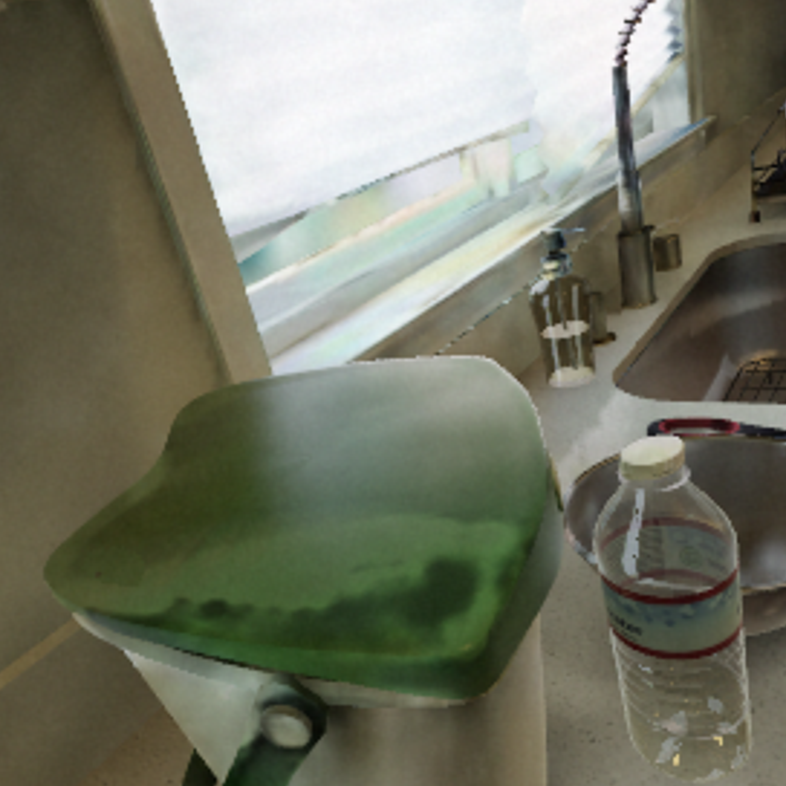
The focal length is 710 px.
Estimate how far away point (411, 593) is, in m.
0.24
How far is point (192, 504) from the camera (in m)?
0.33
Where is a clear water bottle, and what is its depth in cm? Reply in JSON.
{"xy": [671, 709], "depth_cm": 36.5}
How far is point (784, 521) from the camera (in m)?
0.53
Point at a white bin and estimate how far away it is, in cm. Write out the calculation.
Location: (322, 556)
Edges: (80, 624), (540, 654)
Span in the image = sqrt((540 - 80)**2 + (654 - 624)**2) = 461 px
Actual span ~ 18.9 cm
Depth = focal length * actual span / span in the image = 710 * 18.9 / 461 = 29.1 cm
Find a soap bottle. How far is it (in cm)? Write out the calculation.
Location: (573, 353)
Edges: (557, 228), (564, 386)
Span in the image = sqrt((564 - 557)**2 + (386 - 228)**2) = 158 px
Actual span ~ 19.1 cm
Depth = focal length * actual span / span in the image = 710 * 19.1 / 158 = 85.8 cm
